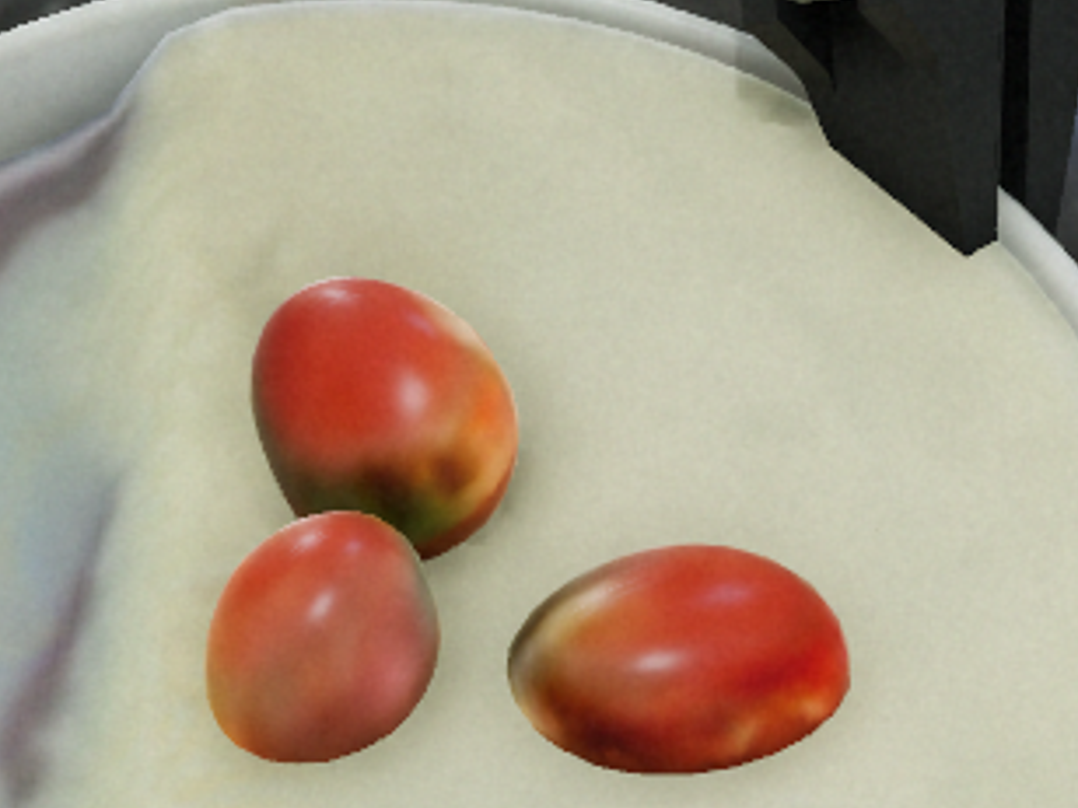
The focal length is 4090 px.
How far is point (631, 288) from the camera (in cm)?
35.3
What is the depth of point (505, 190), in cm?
36.1
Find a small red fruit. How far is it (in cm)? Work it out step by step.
Position in the image: (418, 393)
Edge pixels: (252, 369), (517, 460)
Apparent span = sqrt((517 - 252)^2 + (460 - 369)^2) = 280 px
Actual span: about 2.4 cm
Depth = focal length * actual span / apparent span = 4090 * 2.4 / 280 = 35.1 cm
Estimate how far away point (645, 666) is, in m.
0.32
